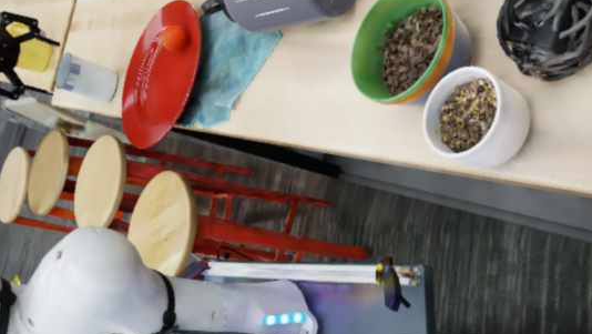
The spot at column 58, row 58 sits 158.1 centimetres from the camera.
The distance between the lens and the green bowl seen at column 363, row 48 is 61.5 centimetres.
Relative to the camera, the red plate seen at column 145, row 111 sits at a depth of 109.0 centimetres.
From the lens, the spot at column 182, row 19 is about 102.9 centimetres away.
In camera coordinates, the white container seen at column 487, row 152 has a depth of 48.4 centimetres.
